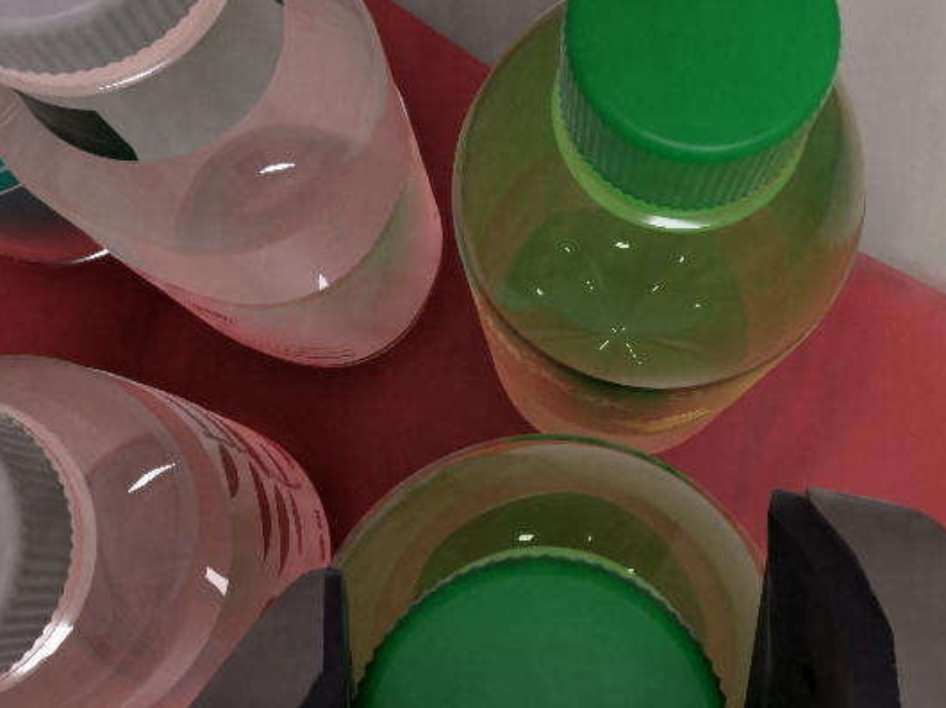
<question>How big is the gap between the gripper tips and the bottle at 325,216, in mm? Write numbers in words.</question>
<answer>one hundred nine millimetres</answer>
